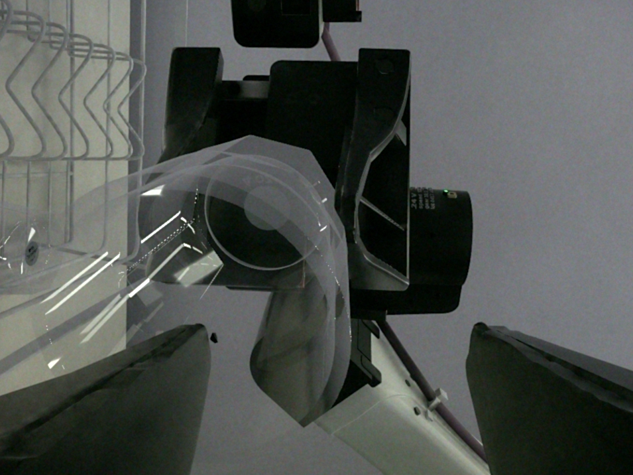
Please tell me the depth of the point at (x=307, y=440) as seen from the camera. 0.794 m.
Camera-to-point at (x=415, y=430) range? 0.370 m.
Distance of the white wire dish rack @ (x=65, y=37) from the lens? 0.349 m.
